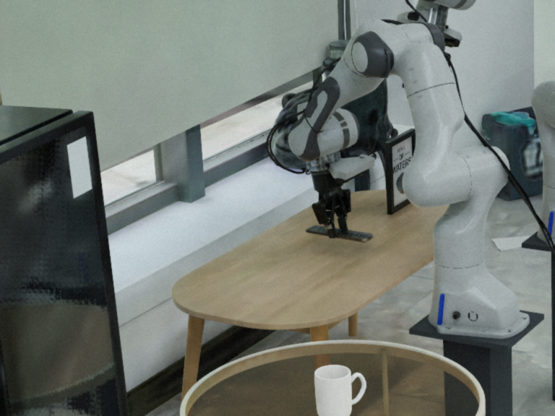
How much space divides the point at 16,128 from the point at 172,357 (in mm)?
1406

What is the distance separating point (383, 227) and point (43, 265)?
1.391 m

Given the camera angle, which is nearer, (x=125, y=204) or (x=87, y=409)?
(x=87, y=409)

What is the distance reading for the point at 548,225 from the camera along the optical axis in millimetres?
3980

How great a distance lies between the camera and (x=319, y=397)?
308.1cm

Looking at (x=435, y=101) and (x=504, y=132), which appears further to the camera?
(x=504, y=132)

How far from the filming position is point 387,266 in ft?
12.781

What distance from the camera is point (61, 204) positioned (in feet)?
9.910

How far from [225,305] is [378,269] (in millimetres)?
412

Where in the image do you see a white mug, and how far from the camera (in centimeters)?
[334, 384], 305.7 centimeters

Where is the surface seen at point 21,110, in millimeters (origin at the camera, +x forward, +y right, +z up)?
(3132, -505, 192)

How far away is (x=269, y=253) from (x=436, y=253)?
67.0 cm

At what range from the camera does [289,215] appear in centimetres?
466.9

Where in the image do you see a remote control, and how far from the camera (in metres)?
[350, 235], 3.992 metres

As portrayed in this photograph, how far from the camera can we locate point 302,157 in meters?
3.829

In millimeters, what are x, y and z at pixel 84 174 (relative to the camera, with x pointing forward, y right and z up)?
(3077, -374, 65)

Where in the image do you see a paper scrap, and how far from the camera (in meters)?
[512, 243], 5.292 meters

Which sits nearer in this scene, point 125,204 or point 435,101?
point 435,101

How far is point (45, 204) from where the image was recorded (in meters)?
2.976

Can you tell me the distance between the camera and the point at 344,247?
13.283 feet
